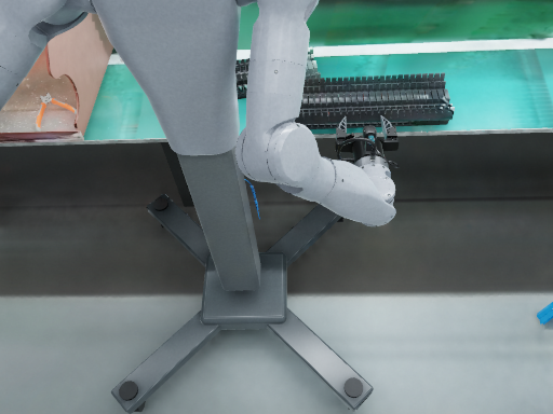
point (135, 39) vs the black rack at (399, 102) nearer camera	point (135, 39)
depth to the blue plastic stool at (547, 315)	1675 millimetres
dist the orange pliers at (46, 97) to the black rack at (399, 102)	942 millimetres
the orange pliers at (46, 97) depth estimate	1402 millimetres
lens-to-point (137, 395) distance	1535 millimetres
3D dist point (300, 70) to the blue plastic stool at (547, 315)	1344 millimetres
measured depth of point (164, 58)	858 millimetres
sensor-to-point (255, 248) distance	1508 millimetres
